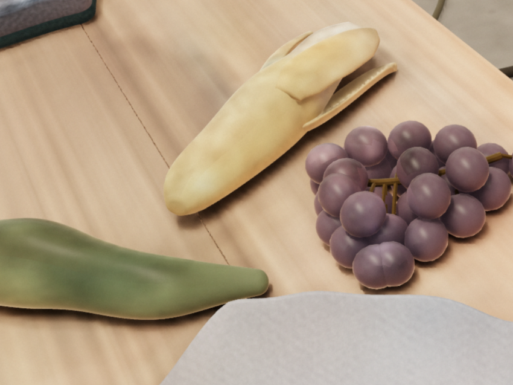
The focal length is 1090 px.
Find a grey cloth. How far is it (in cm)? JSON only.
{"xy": [412, 384], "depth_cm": 34.9}
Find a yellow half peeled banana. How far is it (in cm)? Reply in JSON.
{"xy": [313, 72], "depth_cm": 46.7}
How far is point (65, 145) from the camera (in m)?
0.514
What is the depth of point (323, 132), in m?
0.480
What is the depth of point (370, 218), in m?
0.391
